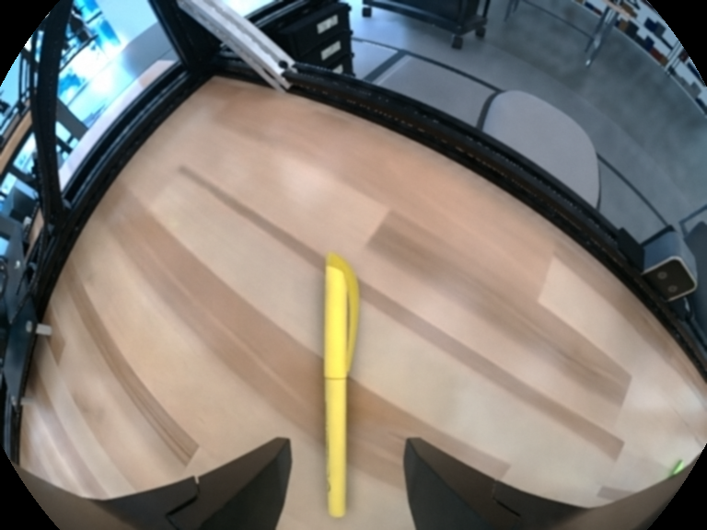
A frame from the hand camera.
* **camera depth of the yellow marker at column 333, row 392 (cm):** 11
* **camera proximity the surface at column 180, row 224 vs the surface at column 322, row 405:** surface at column 322, row 405
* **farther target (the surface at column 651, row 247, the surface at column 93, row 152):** surface at column 93, row 152
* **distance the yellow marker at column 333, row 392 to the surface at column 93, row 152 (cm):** 31
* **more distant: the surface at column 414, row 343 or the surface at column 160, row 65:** surface at column 160, row 65
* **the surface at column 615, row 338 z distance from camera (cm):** 12
